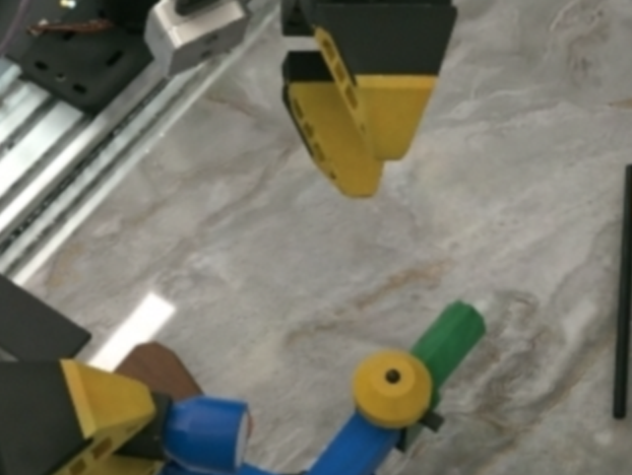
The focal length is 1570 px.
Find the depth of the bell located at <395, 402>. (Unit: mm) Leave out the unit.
709
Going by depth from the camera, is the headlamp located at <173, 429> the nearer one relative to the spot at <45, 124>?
Yes
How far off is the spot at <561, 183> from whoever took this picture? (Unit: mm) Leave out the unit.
1063
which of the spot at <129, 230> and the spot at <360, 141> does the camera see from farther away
spot at <129, 230>
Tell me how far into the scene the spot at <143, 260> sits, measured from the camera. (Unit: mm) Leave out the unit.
1031
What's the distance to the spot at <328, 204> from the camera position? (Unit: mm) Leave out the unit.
1055
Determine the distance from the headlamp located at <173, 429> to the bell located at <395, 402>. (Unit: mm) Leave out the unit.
124
